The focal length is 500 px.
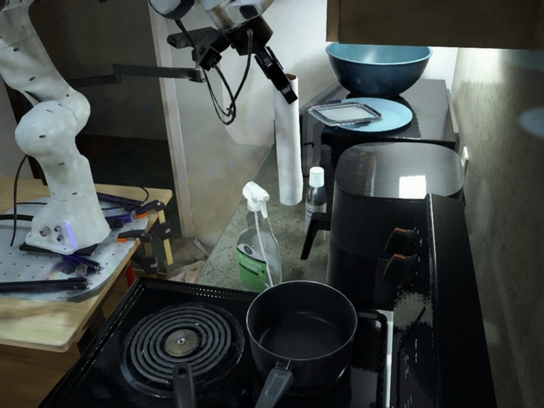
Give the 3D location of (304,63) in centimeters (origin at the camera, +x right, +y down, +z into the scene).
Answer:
(10.9, -47.0, 167.0)

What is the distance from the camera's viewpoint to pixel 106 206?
156.4 centimetres

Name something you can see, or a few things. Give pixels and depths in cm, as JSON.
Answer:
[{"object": "black pot", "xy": [304, 339], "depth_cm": 94.0}, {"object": "container lid", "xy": [350, 114], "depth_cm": 130.4}, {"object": "paper towel roll", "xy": [289, 196], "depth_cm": 108.4}, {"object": "pan", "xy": [187, 400], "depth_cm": 73.8}]

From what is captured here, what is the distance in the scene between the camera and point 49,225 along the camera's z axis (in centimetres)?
131.2

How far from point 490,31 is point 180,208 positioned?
1.60 m

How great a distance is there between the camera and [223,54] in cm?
172.5

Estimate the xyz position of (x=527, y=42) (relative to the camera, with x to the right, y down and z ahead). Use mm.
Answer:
(361, -227, 704)

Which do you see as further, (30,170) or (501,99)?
(30,170)

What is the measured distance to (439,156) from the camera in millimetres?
1058

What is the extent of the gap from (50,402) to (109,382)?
9.7 centimetres

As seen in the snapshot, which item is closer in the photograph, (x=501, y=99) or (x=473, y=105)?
(x=501, y=99)

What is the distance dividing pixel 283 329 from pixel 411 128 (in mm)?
612

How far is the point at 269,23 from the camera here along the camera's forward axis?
163.1cm

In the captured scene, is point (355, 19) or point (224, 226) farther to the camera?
point (224, 226)

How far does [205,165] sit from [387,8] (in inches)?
52.48

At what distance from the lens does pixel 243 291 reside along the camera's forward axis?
1068 millimetres

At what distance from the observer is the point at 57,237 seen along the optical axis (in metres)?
1.33

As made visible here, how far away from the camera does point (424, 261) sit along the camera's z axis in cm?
72.6
